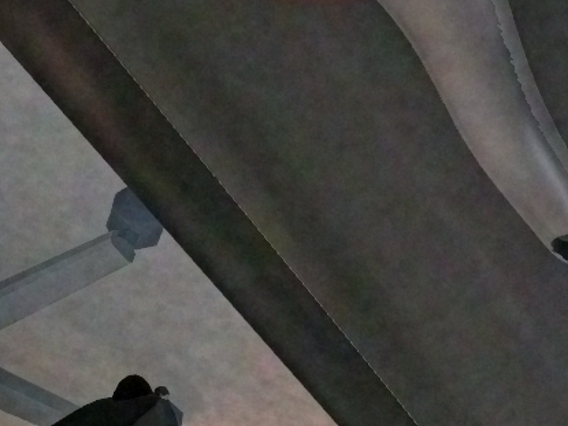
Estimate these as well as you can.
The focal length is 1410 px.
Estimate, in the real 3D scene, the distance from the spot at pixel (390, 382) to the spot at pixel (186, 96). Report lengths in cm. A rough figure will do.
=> 12 cm
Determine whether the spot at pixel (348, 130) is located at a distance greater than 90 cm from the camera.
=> nope
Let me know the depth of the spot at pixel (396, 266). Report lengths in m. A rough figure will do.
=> 0.42 m
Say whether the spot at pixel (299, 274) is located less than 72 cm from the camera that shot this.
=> yep
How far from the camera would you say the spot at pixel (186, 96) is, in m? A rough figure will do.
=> 0.40 m
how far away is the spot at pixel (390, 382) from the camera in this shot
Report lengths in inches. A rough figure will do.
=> 18 in
